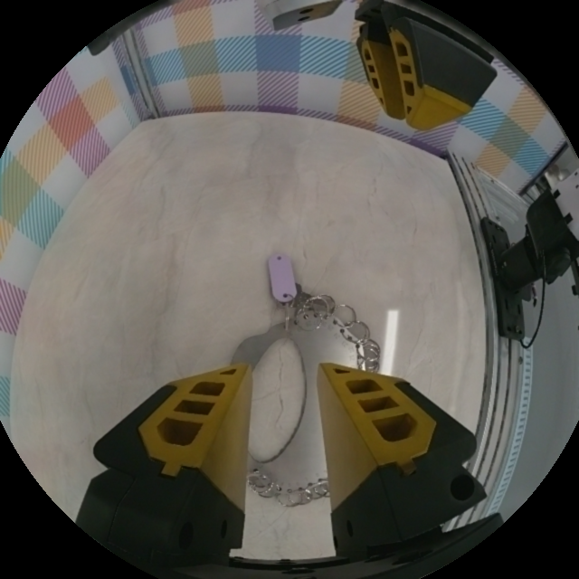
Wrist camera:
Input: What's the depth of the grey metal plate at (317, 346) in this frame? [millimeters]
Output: roughly 180 millimeters
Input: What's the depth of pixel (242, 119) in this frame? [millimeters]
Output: roughly 310 millimeters
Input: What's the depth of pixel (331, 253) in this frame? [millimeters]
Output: roughly 216 millimeters
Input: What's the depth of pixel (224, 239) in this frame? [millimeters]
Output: roughly 218 millimeters
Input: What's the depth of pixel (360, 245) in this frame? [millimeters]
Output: roughly 221 millimeters
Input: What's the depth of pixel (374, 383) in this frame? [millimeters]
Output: roughly 65 millimeters
